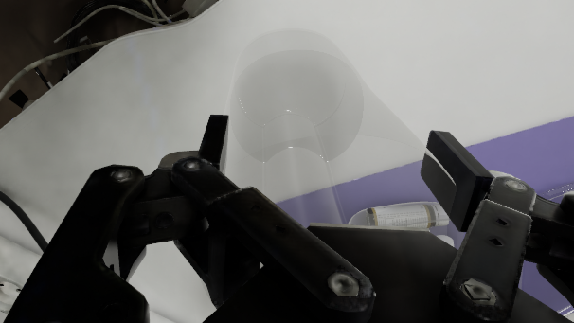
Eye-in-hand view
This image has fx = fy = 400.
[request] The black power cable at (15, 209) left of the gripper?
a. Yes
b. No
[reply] a
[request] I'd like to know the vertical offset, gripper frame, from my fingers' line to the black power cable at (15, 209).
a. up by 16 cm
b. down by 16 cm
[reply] b
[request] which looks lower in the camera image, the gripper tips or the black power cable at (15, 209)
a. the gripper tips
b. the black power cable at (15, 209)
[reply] b
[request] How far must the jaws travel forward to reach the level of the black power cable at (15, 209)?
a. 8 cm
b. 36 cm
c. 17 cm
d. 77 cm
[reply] c
